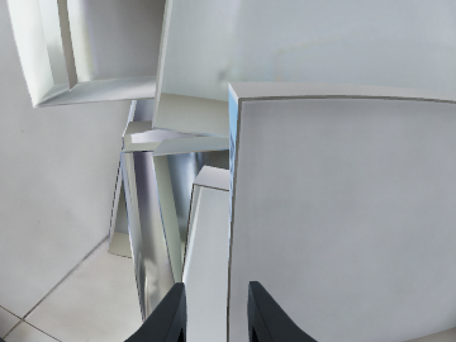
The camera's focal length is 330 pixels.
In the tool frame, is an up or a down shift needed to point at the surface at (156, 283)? down
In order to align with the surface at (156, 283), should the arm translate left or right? left
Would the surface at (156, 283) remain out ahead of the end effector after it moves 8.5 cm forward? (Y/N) Y
